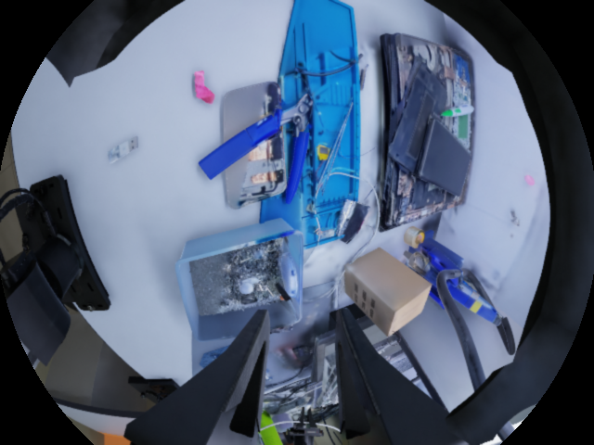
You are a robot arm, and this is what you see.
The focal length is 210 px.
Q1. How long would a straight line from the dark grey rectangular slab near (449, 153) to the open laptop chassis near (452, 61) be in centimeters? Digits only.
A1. 18.4

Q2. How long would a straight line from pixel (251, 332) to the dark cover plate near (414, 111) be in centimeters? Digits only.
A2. 30.7

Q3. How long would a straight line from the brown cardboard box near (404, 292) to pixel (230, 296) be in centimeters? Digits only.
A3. 25.6

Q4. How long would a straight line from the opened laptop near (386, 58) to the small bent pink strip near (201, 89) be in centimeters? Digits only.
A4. 25.0

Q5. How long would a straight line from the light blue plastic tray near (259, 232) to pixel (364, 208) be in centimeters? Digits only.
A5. 16.3

